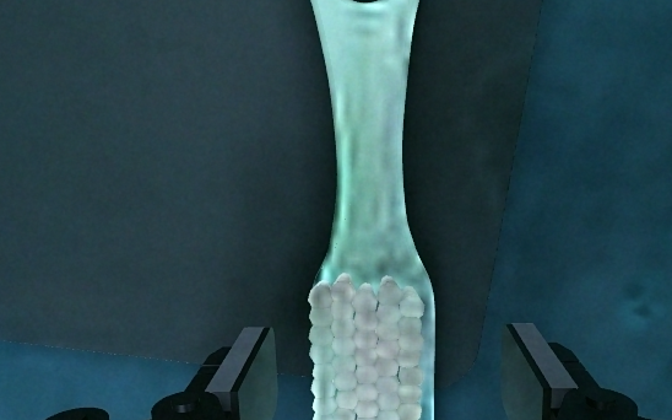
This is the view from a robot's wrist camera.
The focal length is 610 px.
**Question:** How far away does the light green brush at 367,365 sit from the point where this was shot? (Unit: cm) Roughly is fine.
**Answer:** 16 centimetres

**Question:** Quick sanity check: the surface at 446,267 more than 30 centimetres out from the camera?
**Answer:** No

**Question:** depth of the surface at 36,269
(Unit: cm) Roughly is fine.
**Answer:** 18 centimetres

